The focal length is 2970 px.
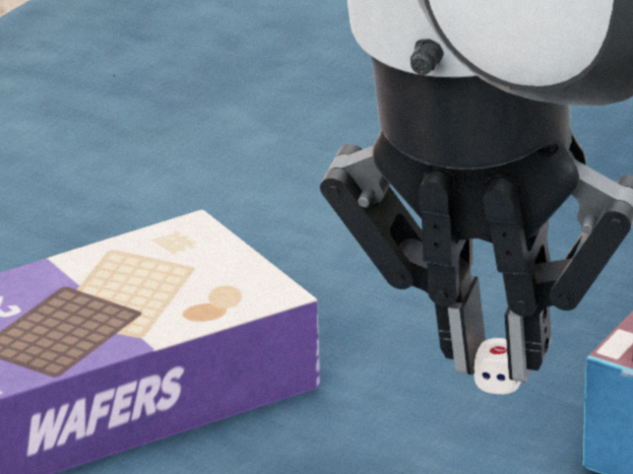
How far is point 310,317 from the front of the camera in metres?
1.338

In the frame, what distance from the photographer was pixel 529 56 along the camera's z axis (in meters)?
0.952

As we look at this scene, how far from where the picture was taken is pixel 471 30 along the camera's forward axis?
3.142 feet

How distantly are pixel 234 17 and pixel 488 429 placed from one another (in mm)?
444

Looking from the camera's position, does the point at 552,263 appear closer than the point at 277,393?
Yes

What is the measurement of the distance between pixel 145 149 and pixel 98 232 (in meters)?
0.089

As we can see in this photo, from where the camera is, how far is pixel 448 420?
4.376 ft

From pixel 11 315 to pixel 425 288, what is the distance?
215mm

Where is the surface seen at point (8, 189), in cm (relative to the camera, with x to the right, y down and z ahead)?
(-15.9, -2.5, 152.9)

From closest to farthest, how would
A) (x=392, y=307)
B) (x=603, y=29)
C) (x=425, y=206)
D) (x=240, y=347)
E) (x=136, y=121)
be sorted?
(x=603, y=29), (x=425, y=206), (x=240, y=347), (x=392, y=307), (x=136, y=121)

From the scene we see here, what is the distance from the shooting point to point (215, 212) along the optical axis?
1.503 metres

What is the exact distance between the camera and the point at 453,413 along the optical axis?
4.392 feet

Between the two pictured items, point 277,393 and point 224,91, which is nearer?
point 277,393

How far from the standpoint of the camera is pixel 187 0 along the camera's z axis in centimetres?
171.8

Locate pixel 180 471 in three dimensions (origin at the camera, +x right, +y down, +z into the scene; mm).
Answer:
(-60, 103, 1305)

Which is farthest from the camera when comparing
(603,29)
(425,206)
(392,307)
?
(392,307)

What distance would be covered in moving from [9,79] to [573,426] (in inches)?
17.87

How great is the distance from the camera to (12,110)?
1605mm

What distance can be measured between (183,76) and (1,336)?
35.2 centimetres

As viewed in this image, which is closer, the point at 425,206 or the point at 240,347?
the point at 425,206

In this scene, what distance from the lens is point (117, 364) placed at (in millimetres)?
1296

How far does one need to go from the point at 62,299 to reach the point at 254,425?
0.104 meters

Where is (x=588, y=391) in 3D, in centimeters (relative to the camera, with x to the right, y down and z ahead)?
(11.7, 6.6, 127.7)
